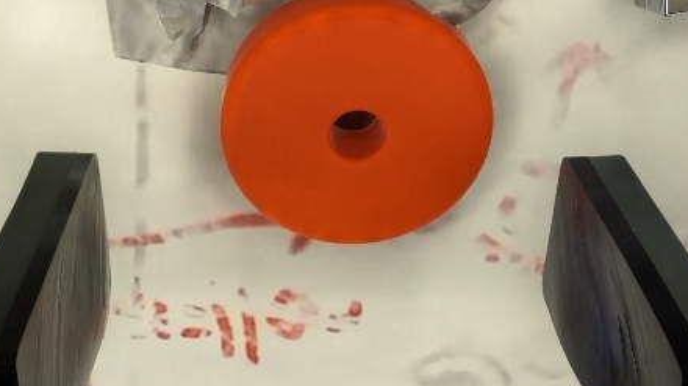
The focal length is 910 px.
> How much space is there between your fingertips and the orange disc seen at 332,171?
8 millimeters
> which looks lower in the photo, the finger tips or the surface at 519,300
the surface at 519,300
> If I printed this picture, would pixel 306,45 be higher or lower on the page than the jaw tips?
higher
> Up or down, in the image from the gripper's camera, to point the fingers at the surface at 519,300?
down
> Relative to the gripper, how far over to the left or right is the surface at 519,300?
33 millimeters right
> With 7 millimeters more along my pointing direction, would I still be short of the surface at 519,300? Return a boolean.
true
